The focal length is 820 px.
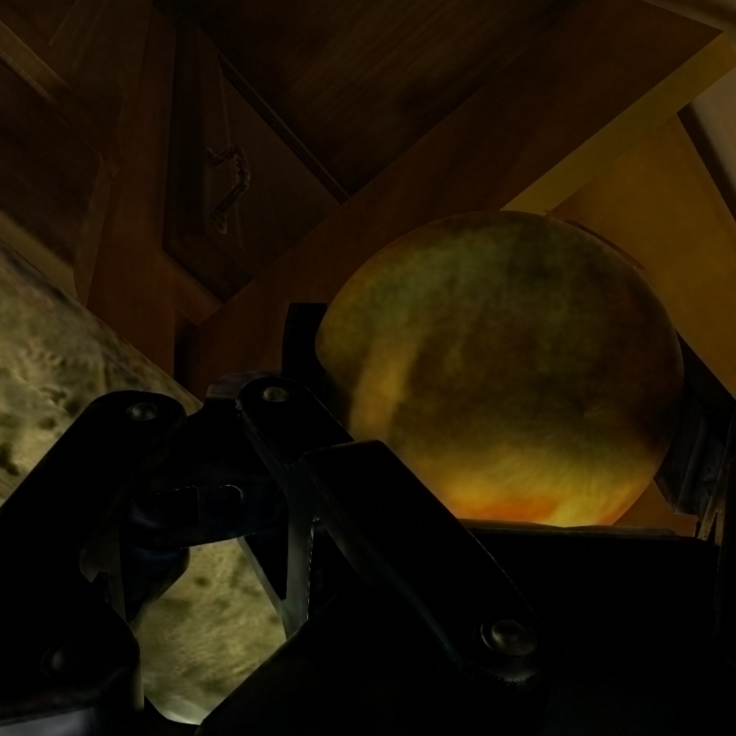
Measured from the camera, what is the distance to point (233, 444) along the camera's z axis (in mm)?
119

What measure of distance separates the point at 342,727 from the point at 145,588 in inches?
2.04

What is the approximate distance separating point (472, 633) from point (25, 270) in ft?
0.504

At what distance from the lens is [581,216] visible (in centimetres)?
38.4

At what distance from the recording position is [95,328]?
7.92 inches

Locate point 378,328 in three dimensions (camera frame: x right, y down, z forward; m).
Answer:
(0.002, -0.006, 0.129)

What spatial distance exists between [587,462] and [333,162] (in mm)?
1041

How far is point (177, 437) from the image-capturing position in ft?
0.370

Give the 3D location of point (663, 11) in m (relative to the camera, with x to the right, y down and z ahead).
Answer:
(0.105, -0.127, 0.290)

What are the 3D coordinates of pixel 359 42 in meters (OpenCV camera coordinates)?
(-0.011, -0.415, 1.041)

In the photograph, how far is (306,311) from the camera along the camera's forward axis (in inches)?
6.14

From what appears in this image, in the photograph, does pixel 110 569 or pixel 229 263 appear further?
pixel 229 263

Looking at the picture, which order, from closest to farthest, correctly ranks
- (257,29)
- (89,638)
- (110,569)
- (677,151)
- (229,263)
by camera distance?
1. (89,638)
2. (110,569)
3. (677,151)
4. (229,263)
5. (257,29)

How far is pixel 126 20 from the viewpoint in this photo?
0.581 metres

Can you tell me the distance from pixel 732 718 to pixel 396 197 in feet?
0.916

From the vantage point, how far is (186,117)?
590 millimetres

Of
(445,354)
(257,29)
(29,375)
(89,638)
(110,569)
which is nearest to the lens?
(89,638)

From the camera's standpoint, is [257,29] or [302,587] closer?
[302,587]

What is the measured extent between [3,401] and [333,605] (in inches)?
5.29

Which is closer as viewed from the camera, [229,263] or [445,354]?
[445,354]

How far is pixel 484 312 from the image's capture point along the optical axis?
124 millimetres

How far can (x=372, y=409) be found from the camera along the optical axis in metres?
0.127
